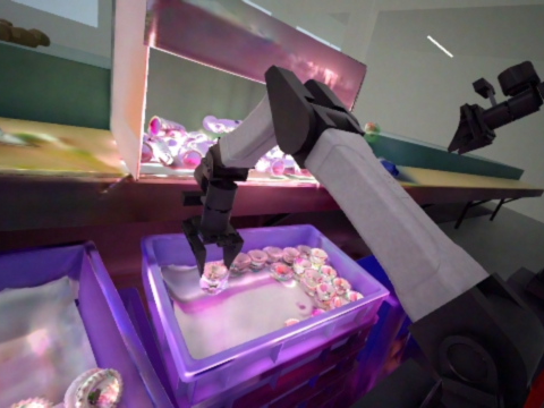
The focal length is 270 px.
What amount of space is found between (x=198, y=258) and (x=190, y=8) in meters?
0.457

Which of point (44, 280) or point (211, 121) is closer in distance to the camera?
point (44, 280)

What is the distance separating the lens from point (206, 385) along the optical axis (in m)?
0.515

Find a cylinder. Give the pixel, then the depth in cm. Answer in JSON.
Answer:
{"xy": [163, 154], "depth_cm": 76.1}

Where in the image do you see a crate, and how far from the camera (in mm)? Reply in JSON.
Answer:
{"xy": [283, 373], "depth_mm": 667}

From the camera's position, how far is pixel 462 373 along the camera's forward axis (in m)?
0.171

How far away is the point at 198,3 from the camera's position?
48.7cm

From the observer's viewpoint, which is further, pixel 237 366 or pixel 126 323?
pixel 237 366

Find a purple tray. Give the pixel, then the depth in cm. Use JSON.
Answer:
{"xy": [289, 342], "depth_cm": 60.7}

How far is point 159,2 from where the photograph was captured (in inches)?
18.20

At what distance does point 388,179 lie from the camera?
10.02 inches

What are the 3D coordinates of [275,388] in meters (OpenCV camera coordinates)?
(0.013, 0.433, 0.640)

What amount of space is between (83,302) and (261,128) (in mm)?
524

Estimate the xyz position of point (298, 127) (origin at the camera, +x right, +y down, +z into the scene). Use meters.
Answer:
(0.031, -0.085, 0.299)

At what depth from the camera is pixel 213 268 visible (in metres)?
0.636

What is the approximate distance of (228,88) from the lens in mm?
971

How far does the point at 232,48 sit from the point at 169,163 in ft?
1.056

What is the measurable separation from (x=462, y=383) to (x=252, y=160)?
0.407 m

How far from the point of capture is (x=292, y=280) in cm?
86.9

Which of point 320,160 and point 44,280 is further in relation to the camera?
point 44,280
